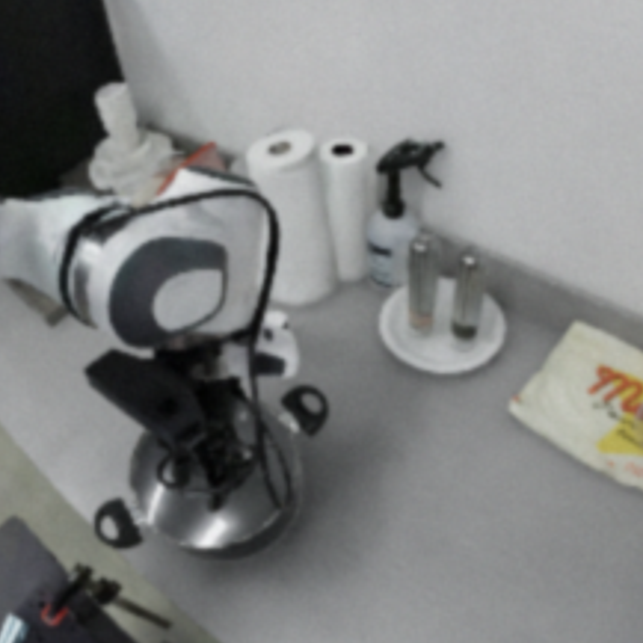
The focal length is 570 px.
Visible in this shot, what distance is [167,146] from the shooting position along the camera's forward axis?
1.391 m

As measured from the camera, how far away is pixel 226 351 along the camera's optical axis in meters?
0.492

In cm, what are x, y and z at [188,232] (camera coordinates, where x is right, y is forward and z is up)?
(-10.0, 41.5, 6.5)

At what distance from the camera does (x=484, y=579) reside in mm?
719

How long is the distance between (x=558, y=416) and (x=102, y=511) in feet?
2.359

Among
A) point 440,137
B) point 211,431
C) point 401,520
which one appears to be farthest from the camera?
point 440,137

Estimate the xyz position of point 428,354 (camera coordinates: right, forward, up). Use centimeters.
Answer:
(18.7, 98.9, -5.8)

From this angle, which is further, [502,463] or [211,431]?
[502,463]

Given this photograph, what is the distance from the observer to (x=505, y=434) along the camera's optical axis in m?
0.869

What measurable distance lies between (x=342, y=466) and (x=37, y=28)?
3.899 feet

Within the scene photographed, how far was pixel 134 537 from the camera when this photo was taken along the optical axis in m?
0.708

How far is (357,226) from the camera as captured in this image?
1032 mm

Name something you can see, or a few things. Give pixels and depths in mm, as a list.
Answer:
- thin white paper roll (360, 188): 973 mm

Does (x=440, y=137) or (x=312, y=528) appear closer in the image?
(x=312, y=528)

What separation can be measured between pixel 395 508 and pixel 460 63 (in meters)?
0.682

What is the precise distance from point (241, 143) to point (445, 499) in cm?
91.5

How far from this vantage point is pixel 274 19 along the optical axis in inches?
38.20

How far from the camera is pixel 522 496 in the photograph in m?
0.794
